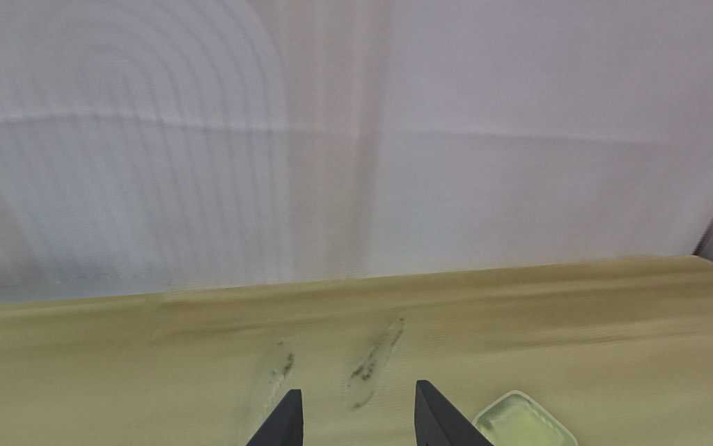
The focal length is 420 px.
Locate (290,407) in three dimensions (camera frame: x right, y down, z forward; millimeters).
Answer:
(-15, 42, 95)

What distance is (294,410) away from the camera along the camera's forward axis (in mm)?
94

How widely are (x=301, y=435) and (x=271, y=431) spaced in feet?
0.089

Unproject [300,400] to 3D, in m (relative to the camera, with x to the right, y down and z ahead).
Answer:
(-0.014, 0.045, 0.105)

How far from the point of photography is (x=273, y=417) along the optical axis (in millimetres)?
90

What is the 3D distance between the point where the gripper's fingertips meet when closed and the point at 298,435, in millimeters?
17

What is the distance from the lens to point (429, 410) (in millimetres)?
88

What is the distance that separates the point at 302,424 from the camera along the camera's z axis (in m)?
0.109

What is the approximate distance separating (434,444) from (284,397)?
0.037 meters

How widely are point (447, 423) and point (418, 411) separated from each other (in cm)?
2.3

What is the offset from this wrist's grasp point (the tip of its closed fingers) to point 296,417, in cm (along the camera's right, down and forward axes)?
(-1.4, -0.2, -1.3)

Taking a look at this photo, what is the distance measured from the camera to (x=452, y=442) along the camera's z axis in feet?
0.242

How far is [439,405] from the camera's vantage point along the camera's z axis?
0.292 ft

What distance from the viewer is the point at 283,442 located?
81 millimetres

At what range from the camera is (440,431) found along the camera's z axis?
0.080 metres

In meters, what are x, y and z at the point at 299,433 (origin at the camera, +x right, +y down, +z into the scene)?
(-0.014, 0.052, 0.103)

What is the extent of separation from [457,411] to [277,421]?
3.8cm

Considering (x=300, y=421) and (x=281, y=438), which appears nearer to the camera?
(x=281, y=438)

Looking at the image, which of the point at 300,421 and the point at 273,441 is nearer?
the point at 273,441

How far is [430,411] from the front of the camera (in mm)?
88

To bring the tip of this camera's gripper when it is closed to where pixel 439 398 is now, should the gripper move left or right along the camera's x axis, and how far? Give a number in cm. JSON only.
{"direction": "right", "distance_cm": 1.8}

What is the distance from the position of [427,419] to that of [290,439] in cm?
3.0

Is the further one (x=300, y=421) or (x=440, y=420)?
(x=300, y=421)
